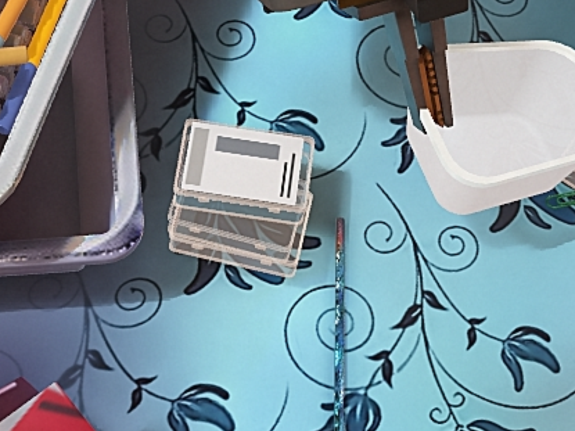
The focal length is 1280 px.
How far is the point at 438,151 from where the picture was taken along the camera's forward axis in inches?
24.00

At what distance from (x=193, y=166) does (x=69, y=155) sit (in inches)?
3.68

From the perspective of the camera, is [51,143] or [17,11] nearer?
[17,11]

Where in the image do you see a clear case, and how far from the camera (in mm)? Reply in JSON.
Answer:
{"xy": [200, 234], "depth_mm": 654}

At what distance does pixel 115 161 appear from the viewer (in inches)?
24.75

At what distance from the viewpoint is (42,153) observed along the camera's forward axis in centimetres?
70.5

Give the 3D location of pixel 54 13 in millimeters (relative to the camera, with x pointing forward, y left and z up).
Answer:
(649, 118, 103)

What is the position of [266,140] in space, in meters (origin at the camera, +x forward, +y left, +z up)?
(0.658, 0.011, 0.038)

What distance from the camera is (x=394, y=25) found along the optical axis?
0.606 metres

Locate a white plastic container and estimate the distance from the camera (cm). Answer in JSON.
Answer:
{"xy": [534, 85], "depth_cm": 68.0}

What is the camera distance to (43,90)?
0.563m

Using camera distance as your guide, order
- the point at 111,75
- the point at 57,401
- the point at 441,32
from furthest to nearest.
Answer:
the point at 111,75 > the point at 441,32 > the point at 57,401

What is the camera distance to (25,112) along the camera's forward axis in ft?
1.827

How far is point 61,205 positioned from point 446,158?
0.217 metres

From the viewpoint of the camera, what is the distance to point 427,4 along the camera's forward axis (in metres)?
0.557

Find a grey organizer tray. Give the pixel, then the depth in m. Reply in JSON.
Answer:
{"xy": [50, 68], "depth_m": 0.568}

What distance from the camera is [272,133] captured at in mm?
660

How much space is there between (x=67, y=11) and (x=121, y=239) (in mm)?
110

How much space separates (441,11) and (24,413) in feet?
0.820
